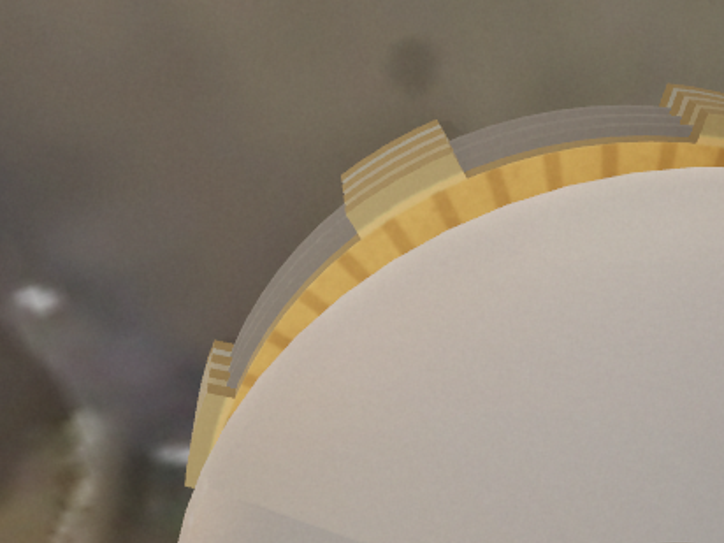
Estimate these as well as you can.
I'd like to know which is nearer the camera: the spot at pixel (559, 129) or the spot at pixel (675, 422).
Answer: spot at pixel (675, 422)
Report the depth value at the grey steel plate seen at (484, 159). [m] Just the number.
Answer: 0.146
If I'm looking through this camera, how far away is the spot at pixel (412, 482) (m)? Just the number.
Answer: 0.129
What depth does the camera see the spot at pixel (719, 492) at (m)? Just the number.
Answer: 0.132
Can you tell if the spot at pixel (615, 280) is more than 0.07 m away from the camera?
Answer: yes
